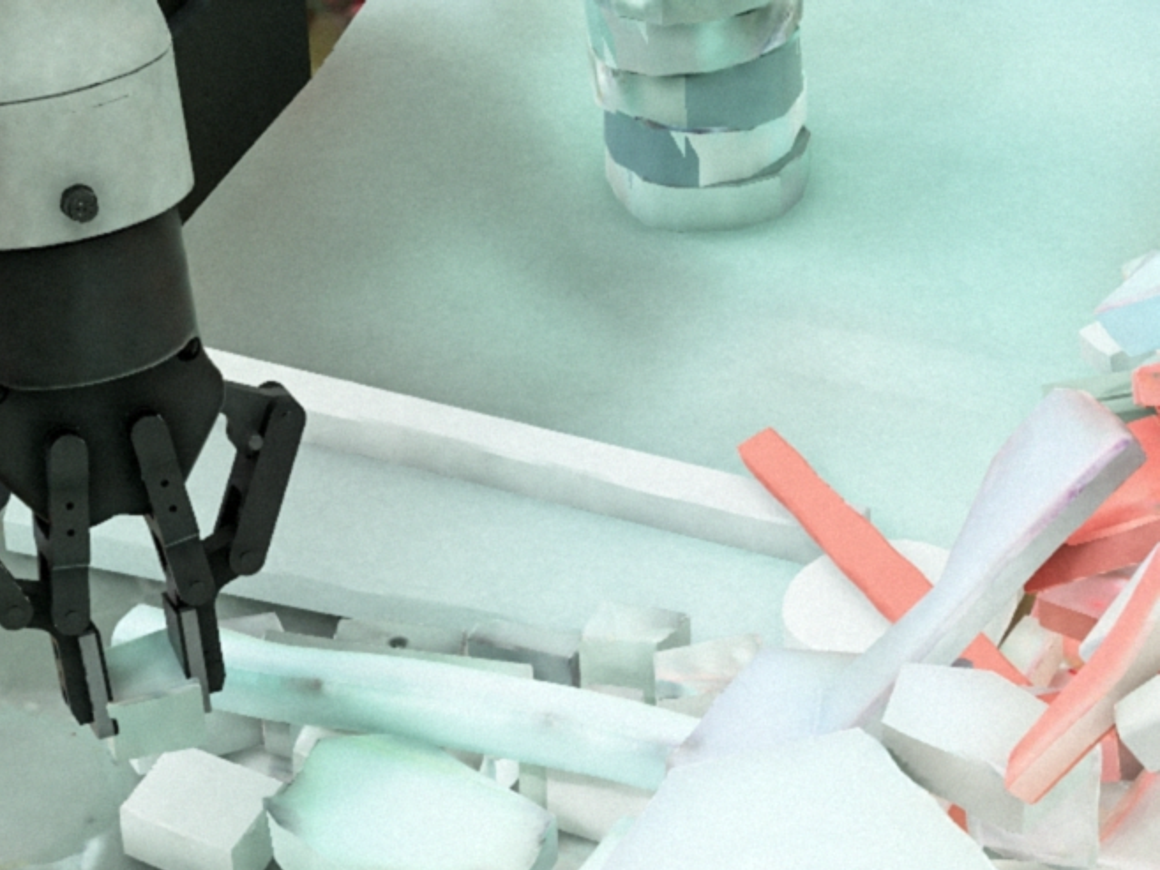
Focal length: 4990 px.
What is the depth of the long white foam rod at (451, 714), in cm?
168.4
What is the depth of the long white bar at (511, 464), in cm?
188.0
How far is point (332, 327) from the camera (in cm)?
195.2
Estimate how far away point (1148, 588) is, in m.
1.442
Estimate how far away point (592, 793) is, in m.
1.710
